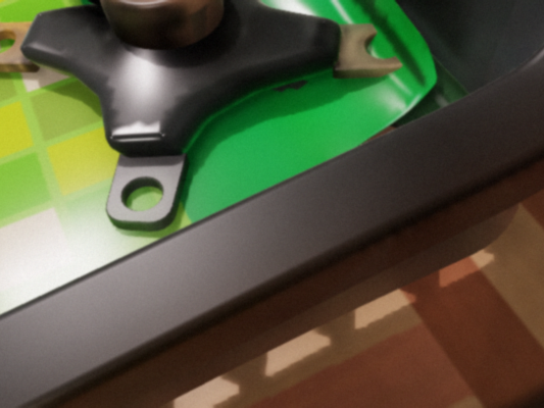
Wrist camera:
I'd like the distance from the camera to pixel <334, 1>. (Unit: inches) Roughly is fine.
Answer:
8 in
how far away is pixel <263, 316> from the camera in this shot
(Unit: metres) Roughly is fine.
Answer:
0.10 m
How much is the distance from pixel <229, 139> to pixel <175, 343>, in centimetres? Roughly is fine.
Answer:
9 cm
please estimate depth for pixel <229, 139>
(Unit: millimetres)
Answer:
182 mm
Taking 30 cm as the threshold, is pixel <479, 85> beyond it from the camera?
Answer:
no
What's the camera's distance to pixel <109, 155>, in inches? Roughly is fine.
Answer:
7 in
